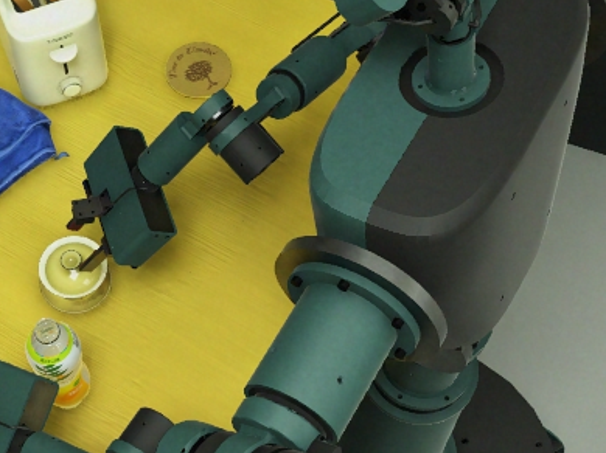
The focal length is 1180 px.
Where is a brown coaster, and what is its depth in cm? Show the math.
Pixel: (185, 70)
Opposite edges: (165, 70), (231, 70)
Span in pixels = 231 − 165 = 66 px
Actual span ≈ 9.6 cm
Depth = focal length × actual span / span in pixels = 1180 × 9.6 / 66 = 171.6 cm
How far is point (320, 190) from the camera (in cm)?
102.5
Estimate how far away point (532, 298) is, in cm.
235.1
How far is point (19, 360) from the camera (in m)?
1.55
